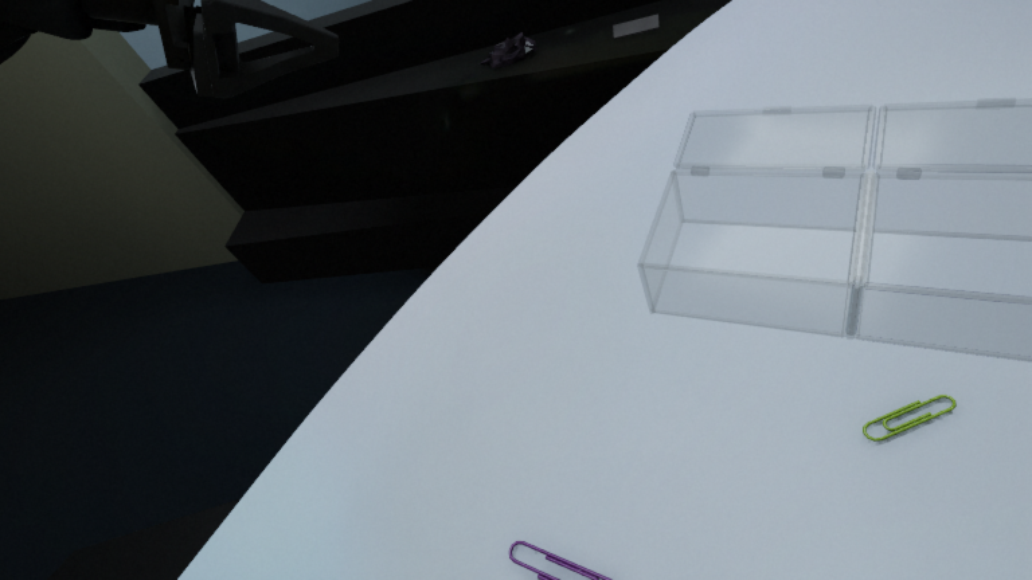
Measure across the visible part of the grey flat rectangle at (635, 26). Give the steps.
Actual span: about 7.9 cm
Edge pixels: (614, 32), (658, 21)
Apparent span = sqrt((658 - 614)^2 + (32 - 21)^2) = 45 px
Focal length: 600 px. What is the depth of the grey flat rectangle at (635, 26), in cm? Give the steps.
Depth = focal length * actual span / apparent span = 600 * 7.9 / 45 = 105.3 cm
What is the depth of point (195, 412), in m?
1.462
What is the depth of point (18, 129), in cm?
151.0
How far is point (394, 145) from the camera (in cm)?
133.8
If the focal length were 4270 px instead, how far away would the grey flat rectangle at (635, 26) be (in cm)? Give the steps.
Depth = focal length * actual span / apparent span = 4270 * 7.9 / 45 = 749.6 cm
